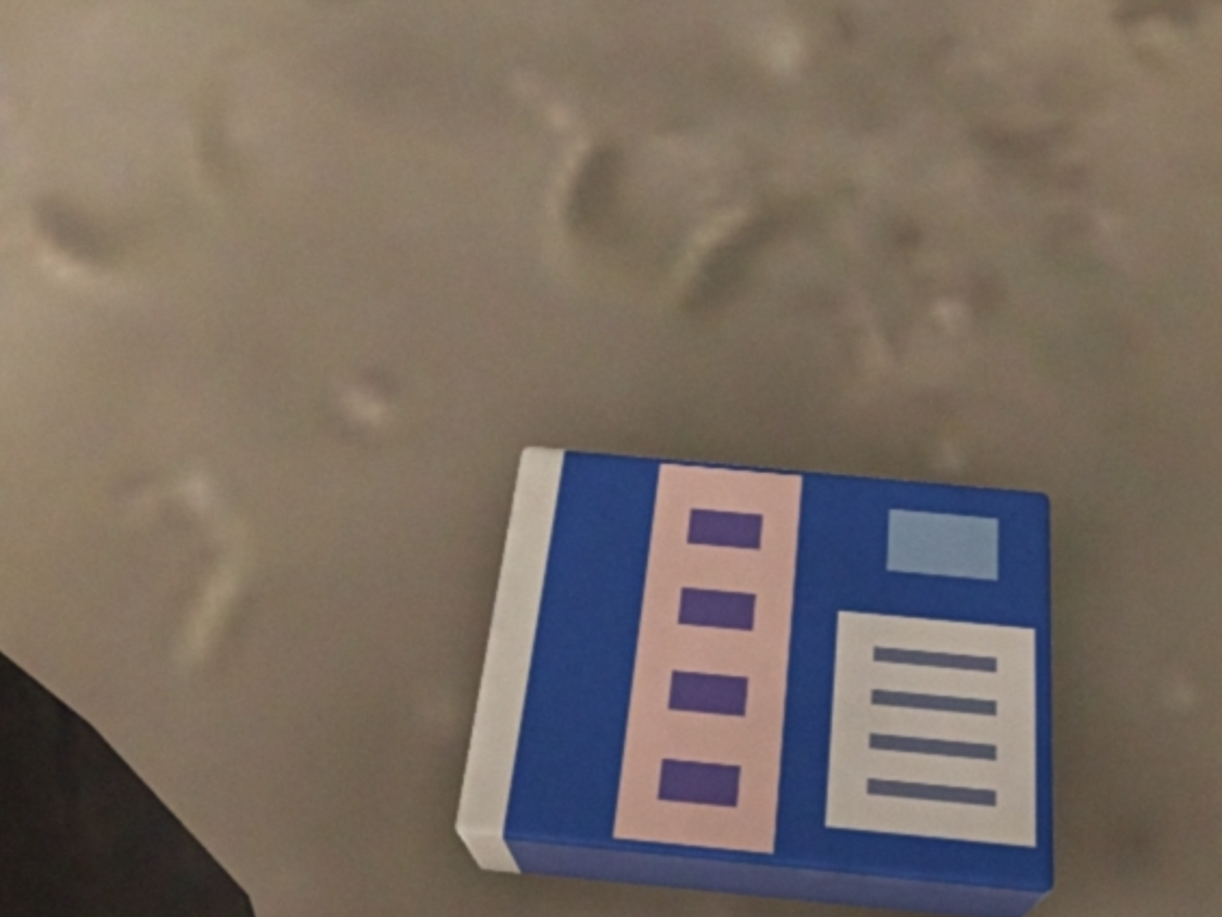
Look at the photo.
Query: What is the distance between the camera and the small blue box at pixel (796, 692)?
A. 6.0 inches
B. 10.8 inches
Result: A
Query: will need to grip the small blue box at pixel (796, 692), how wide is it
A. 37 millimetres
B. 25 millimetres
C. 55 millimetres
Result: C
